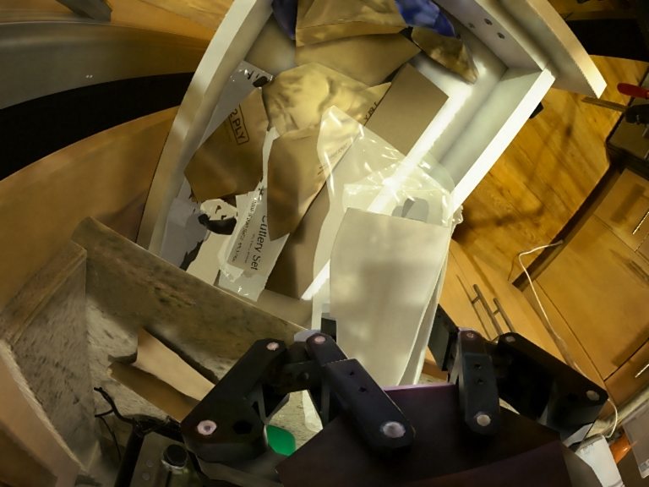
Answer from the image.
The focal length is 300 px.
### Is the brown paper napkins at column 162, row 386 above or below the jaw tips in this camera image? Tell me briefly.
In the camera image, the brown paper napkins at column 162, row 386 is below the jaw tips.

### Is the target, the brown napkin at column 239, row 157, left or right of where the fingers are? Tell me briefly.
left

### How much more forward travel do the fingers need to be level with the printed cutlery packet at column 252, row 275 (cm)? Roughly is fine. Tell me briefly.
15 cm in the pointing direction.

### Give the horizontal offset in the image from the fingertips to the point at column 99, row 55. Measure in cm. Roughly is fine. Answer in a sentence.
It's 21 cm to the left.

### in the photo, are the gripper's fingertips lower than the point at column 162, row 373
No.

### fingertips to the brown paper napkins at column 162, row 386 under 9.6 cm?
No.

